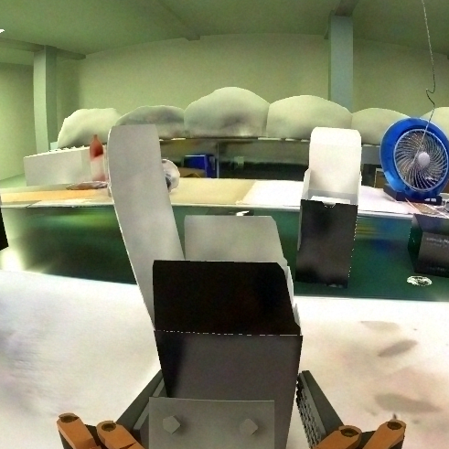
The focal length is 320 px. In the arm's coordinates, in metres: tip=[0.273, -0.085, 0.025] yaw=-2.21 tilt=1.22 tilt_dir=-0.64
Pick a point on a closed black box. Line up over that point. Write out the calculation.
Closed black box: pixel (440, 251)
Going straight down, the gripper lands at: (236, 429)
Gap right in the image ≈ 0.301 m
Gap up in the image ≈ 0.250 m
Image right, in the arm's axes = (cos(yaw), sin(yaw)) = (cos(-2.21), sin(-2.21)) = (-0.597, -0.803)
Image up, in the arm's axes = (-sin(yaw), cos(yaw)) = (0.803, -0.597)
Move = gap right · image right + gap up · image up = 0.301 · (-0.597, -0.803) + 0.250 · (0.803, -0.597) = (0.021, -0.391) m
New position = tip + move = (0.273, -0.085) + (0.021, -0.391) = (0.294, -0.476) m
Length of the move = √(0.021² + (-0.391)²) = 0.392 m
Lined up to begin with (within 0.02 m)? 0.392 ≥ 0.02, so no
